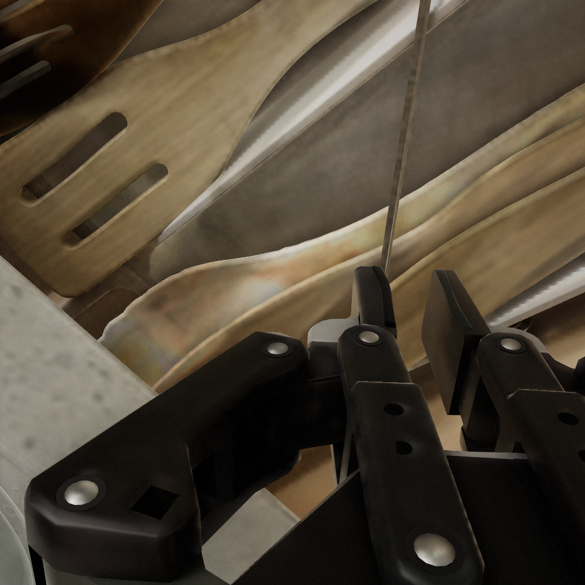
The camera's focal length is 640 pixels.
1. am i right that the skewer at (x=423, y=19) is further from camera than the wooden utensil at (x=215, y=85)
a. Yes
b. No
b
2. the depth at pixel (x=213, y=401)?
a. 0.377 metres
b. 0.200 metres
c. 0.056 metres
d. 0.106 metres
d
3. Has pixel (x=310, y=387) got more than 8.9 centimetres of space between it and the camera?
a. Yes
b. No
a
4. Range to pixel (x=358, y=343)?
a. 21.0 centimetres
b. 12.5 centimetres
b
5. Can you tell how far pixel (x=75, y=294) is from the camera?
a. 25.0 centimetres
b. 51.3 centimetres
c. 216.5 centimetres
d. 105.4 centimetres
a
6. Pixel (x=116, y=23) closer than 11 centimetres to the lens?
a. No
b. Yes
a
